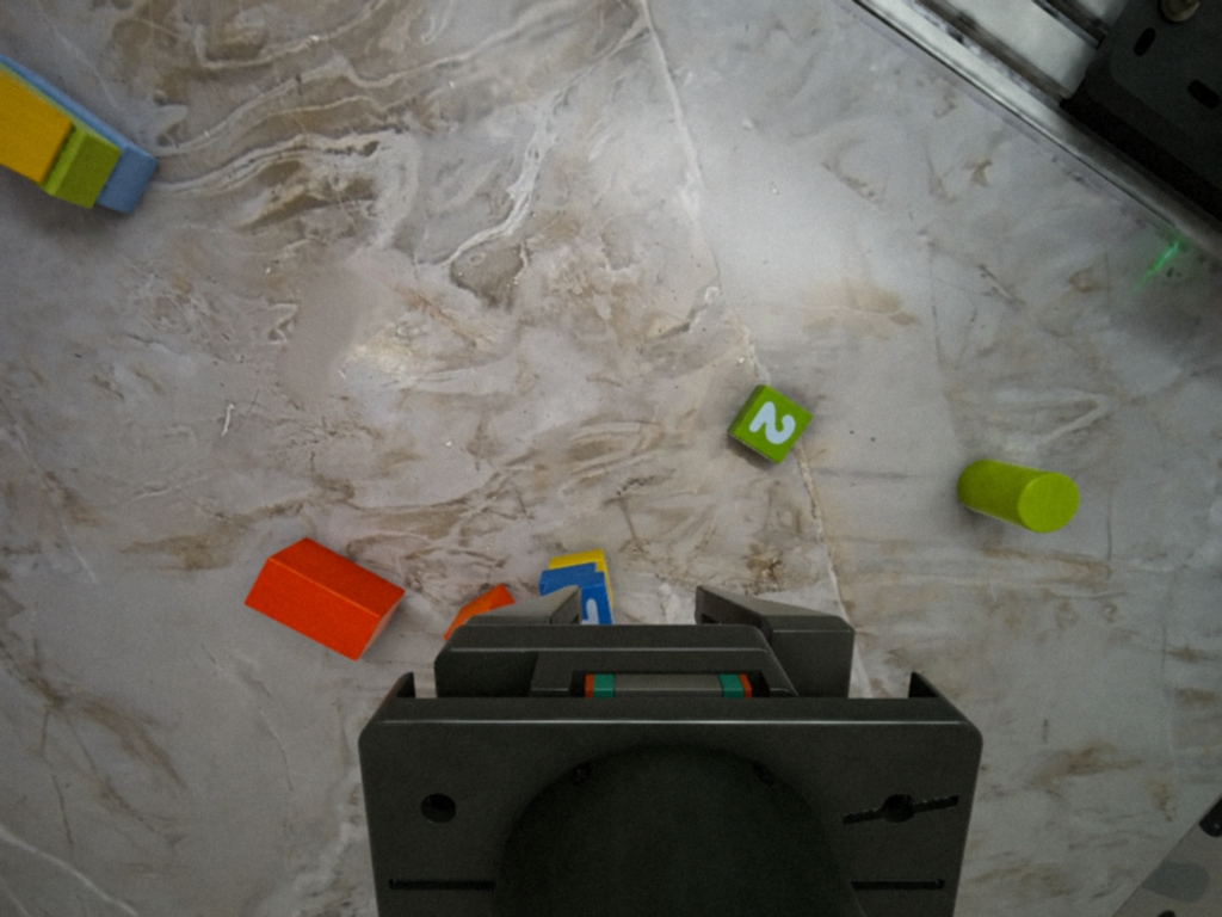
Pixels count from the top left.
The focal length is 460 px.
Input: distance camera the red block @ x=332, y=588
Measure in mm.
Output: 217 mm.
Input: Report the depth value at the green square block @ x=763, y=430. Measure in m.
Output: 0.221 m.
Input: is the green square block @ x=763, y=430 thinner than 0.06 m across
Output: Yep.
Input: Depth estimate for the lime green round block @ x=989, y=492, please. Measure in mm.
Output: 221 mm.
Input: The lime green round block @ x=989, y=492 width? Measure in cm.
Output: 2.8 cm.
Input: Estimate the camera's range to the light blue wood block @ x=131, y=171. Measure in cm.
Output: 20.0 cm.
